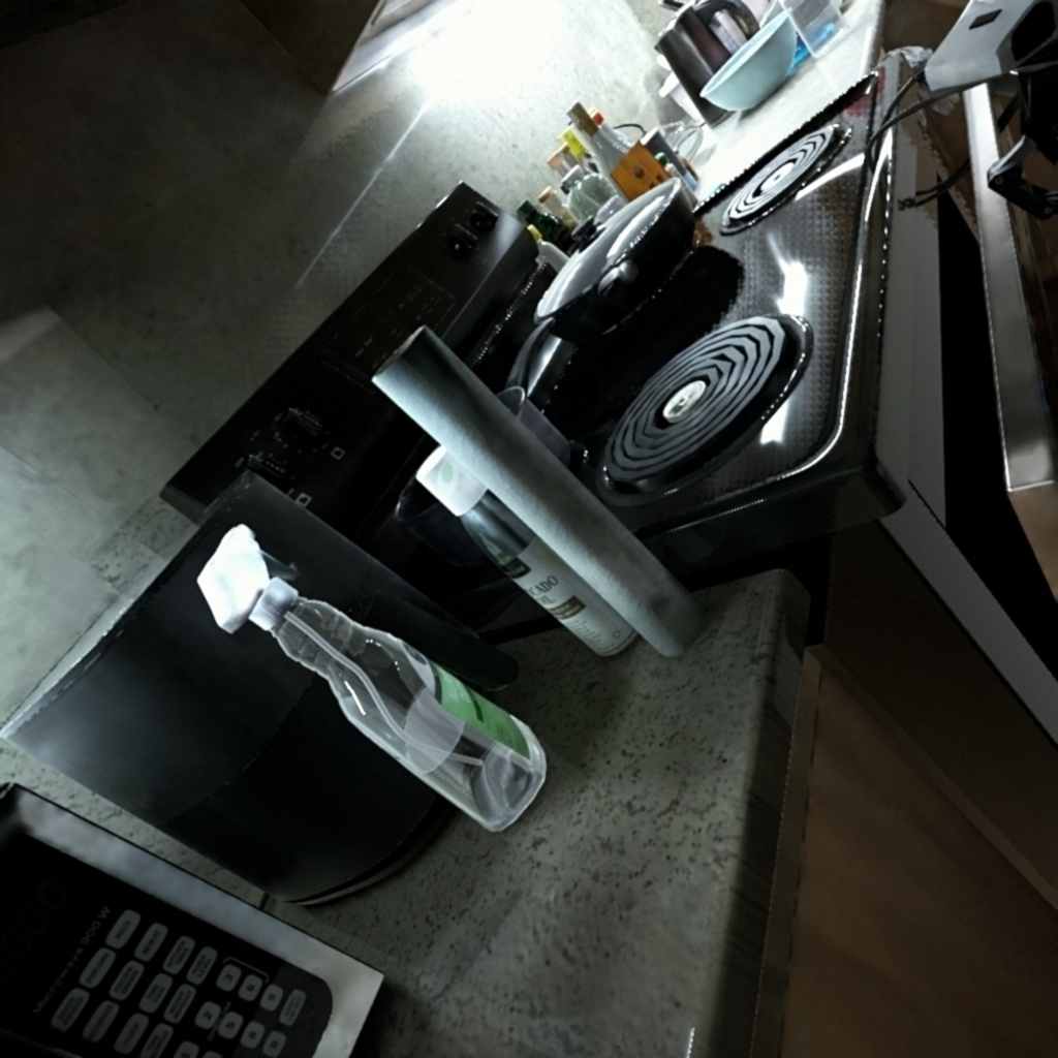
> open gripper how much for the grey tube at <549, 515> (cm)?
Roughly 4.2 cm.
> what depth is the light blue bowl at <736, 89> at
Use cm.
Roughly 143.4 cm.
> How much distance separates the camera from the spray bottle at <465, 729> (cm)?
Roughly 44.8 cm.
